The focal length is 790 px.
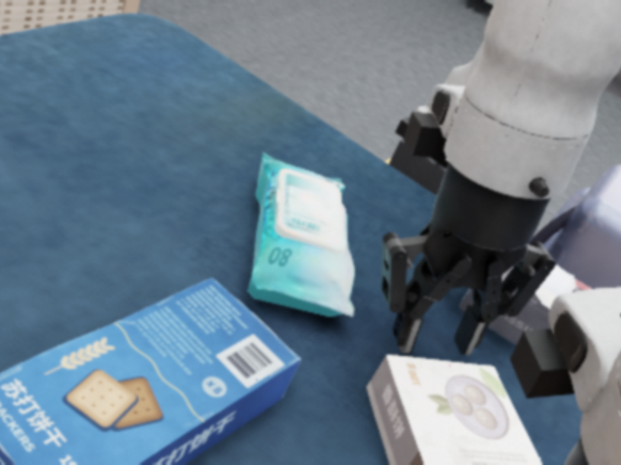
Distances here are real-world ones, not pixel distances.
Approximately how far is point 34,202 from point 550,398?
48.4 centimetres

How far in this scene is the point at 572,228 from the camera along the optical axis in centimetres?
103.6

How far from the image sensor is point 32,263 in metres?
0.61

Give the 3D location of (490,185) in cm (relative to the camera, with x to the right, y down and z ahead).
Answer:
(11.9, -3.1, 52.6)

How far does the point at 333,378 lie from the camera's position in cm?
63.3

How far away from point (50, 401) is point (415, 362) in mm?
283

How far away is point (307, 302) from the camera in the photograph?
0.67 m

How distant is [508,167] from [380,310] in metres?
0.25

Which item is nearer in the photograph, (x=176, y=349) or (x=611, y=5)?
(x=611, y=5)

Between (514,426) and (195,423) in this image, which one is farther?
(514,426)

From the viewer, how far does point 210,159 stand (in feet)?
2.68

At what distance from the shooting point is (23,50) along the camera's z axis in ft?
2.79

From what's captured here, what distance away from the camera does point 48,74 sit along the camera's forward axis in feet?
2.73

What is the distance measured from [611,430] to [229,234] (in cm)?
44.5

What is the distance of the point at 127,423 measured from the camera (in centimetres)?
47.4

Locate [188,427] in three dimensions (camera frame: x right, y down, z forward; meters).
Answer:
(-0.076, 0.121, 0.488)
